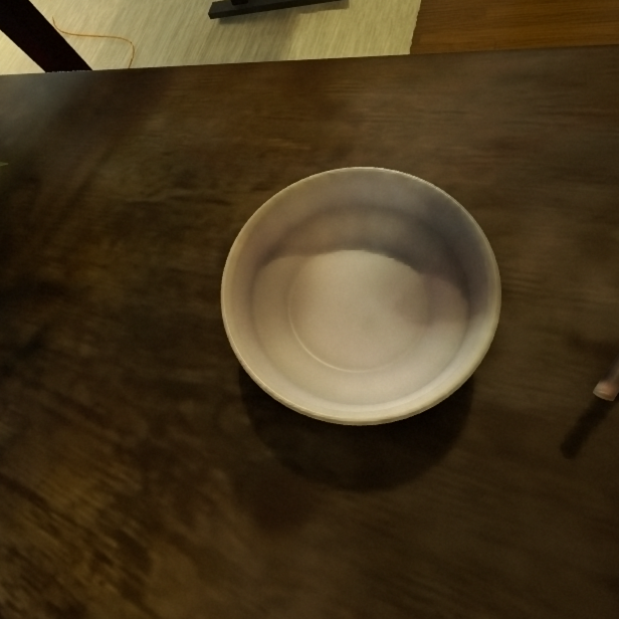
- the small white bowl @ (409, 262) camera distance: 4.8 inches
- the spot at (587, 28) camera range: 40.1 inches
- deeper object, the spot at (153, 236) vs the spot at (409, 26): the spot at (409, 26)
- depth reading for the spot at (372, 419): 3.3 inches
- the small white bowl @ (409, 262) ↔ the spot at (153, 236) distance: 5.3 inches
